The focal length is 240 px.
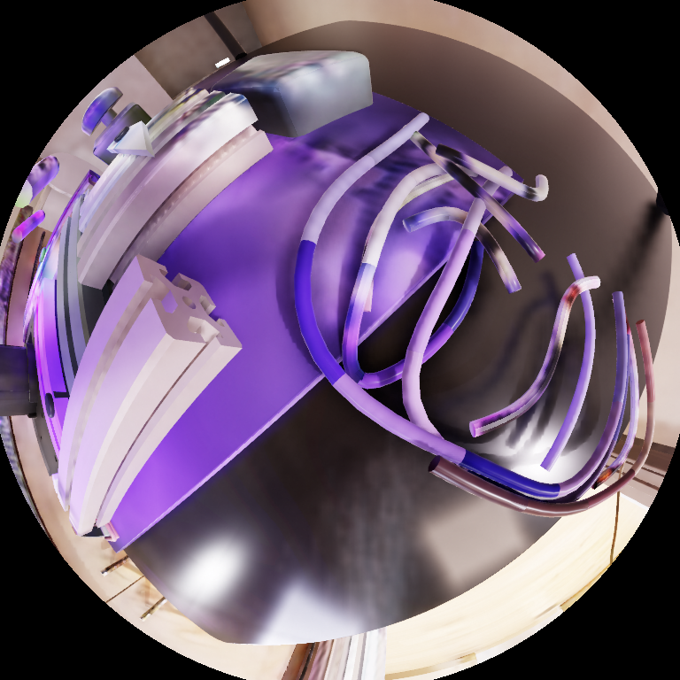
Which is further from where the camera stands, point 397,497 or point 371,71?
point 371,71

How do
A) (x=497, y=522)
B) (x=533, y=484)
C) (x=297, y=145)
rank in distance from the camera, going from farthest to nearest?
(x=297, y=145), (x=497, y=522), (x=533, y=484)

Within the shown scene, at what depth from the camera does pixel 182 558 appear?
0.10 metres

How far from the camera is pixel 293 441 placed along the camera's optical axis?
3.85 inches

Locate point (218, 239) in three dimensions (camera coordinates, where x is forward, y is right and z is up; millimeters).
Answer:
(98, -58, 48)

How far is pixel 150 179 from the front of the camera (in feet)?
0.21

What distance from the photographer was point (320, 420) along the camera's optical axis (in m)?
0.10

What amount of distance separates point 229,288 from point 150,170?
0.07 m

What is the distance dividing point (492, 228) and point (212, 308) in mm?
134

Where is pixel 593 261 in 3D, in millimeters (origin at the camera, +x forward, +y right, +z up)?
(80, 148, 46)

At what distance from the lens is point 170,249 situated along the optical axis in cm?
10.4

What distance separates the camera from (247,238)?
9.5cm

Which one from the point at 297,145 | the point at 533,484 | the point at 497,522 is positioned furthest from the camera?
the point at 297,145

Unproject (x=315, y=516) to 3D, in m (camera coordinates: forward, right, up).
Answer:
(0.093, -0.011, -0.083)

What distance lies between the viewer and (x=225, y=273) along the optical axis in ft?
0.31

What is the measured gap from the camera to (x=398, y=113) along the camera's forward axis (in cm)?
9.2

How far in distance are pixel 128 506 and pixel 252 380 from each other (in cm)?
15.8

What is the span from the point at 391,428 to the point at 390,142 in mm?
105

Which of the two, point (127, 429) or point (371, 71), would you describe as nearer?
point (127, 429)

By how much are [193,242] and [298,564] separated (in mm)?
180

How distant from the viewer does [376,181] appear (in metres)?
0.09

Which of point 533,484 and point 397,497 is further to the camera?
point 397,497

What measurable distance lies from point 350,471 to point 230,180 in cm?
15.0
